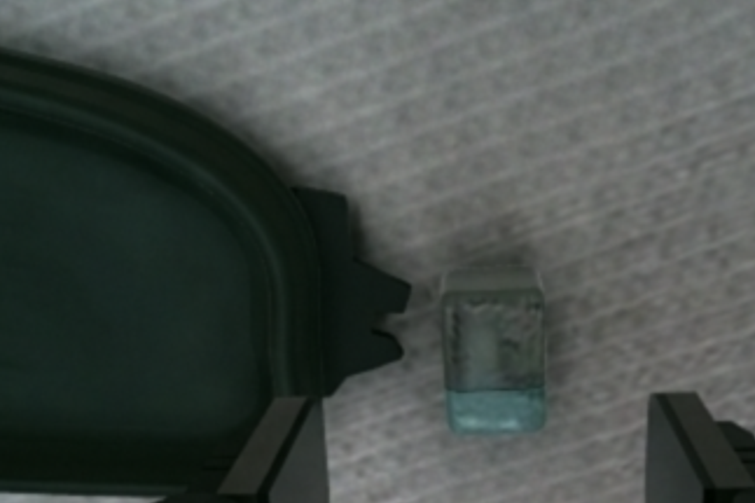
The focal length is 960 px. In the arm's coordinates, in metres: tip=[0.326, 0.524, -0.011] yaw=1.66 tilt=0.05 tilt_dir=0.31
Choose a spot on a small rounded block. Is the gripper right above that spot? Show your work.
Small rounded block: at (470, 417)
Going straight down, the gripper lands at: (482, 328)
Error right in the image ~ -0.003 m
Error up in the image ~ -0.022 m
Image right, in the arm's axes = (cos(yaw), sin(yaw)) = (cos(1.66), sin(1.66)) = (-0.089, 0.996)
Image up, in the arm's axes = (-sin(yaw), cos(yaw)) = (-0.996, -0.089)
Move = error right * image right + error up * image up = -0.003 * (-0.089, 0.996) + (-0.022) * (-0.996, -0.089) = (0.022, -0.001) m
Target = tip + move = (0.326, 0.524) + (0.022, -0.001) = (0.348, 0.523) m
Length of the move = sqrt(0.022**2 + (-0.001)**2) = 0.022 m
Lined up (within 0.02 m)? 0.022 >= 0.02, so no
